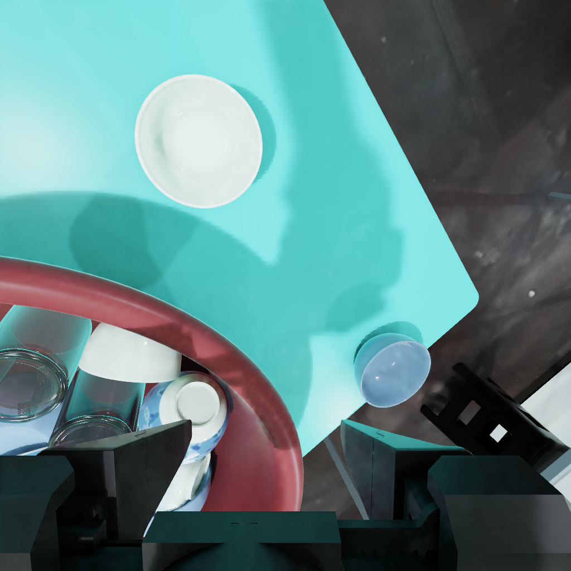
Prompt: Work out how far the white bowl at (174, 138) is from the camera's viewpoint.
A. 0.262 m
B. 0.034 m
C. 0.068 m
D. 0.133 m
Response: A

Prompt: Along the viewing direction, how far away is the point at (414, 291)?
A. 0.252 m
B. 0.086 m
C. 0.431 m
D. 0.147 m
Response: C

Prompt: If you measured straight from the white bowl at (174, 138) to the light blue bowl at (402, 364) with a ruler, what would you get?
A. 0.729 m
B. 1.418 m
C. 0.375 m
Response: C

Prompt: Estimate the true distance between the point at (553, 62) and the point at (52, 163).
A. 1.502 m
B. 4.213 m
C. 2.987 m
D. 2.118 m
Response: A

